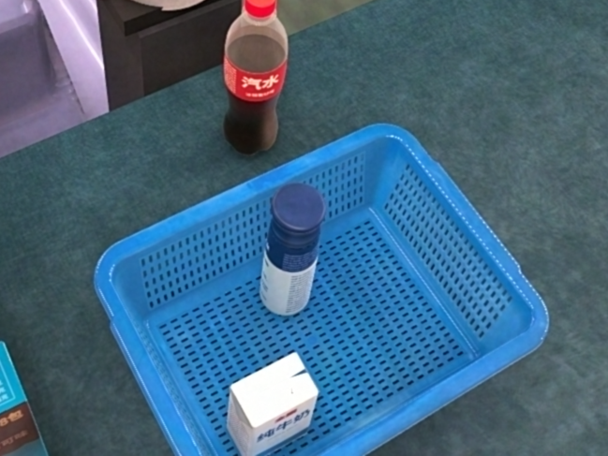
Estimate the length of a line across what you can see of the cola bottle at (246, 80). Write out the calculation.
Physical size: about 5.9 cm
Edge pixels: (224, 78), (282, 85)
Apparent size = sqrt((282 - 224)^2 + (85 - 78)^2) = 58 px
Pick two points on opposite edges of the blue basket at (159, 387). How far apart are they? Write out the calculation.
Physical size: about 35.2 cm
Edge pixels: (145, 396), (488, 225)
Apparent size = sqrt((488 - 145)^2 + (396 - 225)^2) = 383 px
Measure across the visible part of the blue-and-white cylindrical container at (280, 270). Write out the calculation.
Physical size: about 4.9 cm
Edge pixels: (262, 268), (313, 276)
Apparent size = sqrt((313 - 262)^2 + (276 - 268)^2) = 52 px
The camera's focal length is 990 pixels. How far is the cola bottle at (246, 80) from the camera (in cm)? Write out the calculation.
Depth = focal length * physical size / apparent size = 990 * 5.9 / 58 = 100.7 cm
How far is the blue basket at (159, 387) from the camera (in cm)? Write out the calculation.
Depth = focal length * physical size / apparent size = 990 * 35.2 / 383 = 91.0 cm
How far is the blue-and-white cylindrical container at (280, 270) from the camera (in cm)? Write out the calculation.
Depth = focal length * physical size / apparent size = 990 * 4.9 / 52 = 93.3 cm
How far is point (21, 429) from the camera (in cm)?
72.3
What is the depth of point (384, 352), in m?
0.967
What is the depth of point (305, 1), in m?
2.215
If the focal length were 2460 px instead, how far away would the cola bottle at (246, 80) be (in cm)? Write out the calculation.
Depth = focal length * physical size / apparent size = 2460 * 5.9 / 58 = 250.2 cm
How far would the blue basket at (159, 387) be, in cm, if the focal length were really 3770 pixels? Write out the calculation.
Depth = focal length * physical size / apparent size = 3770 * 35.2 / 383 = 346.5 cm
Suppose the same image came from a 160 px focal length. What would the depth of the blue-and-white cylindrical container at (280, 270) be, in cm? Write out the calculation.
Depth = focal length * physical size / apparent size = 160 * 4.9 / 52 = 15.1 cm
